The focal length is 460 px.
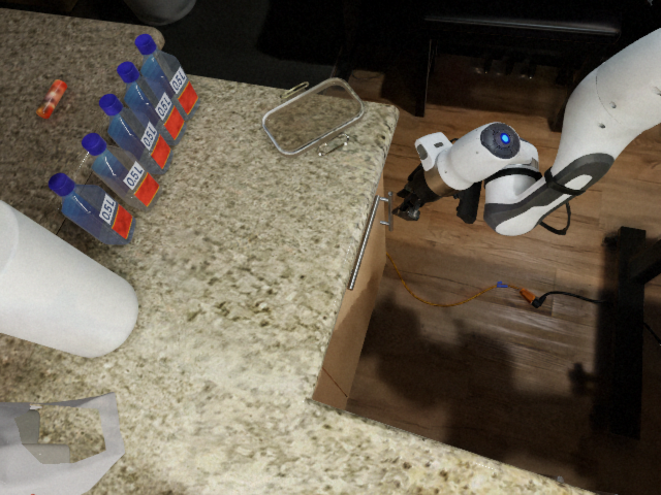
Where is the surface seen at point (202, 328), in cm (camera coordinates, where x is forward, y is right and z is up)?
(75.8, -20.9, -13.3)

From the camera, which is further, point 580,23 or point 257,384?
point 580,23

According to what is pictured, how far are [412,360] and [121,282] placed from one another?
1.032 metres

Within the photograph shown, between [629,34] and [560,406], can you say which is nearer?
[560,406]

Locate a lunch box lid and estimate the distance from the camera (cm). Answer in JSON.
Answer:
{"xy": [339, 99], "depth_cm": 90.0}

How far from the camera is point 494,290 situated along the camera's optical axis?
1.588 m

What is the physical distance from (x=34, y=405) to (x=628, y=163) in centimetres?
194.1

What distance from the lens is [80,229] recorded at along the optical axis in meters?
0.818

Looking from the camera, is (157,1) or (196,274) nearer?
(196,274)

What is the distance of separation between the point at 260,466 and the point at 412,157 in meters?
1.423

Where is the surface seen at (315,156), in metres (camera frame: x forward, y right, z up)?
(0.867, -0.028, 0.171)

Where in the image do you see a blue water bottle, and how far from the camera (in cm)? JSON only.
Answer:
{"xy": [80, 209], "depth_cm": 72.5}

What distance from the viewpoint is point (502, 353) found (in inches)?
59.15

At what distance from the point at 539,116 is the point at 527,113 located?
0.048 meters

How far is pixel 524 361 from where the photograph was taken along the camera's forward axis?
1.484 meters

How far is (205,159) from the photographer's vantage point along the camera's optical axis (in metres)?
0.896

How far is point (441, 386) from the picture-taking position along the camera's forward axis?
58.47 inches

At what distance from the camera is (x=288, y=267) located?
0.783 m

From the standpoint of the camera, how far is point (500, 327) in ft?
5.038
